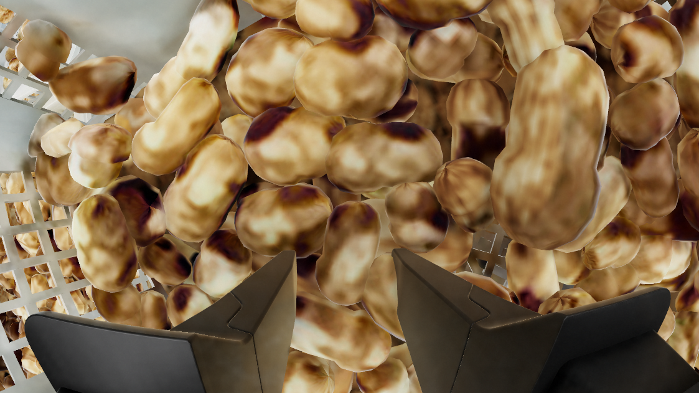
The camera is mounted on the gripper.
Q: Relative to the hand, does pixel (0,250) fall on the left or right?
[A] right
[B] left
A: B
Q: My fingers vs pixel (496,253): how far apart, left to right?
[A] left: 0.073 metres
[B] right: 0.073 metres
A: B
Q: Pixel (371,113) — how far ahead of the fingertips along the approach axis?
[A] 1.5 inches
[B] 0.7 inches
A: B
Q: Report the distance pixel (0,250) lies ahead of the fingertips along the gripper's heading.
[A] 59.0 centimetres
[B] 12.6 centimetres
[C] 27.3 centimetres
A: B
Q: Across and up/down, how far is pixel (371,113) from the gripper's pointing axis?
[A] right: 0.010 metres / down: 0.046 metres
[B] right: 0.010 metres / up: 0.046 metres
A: B
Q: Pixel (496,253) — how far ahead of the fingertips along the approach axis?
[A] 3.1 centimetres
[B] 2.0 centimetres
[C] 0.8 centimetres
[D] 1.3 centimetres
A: A
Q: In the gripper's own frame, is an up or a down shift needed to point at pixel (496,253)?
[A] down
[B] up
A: A
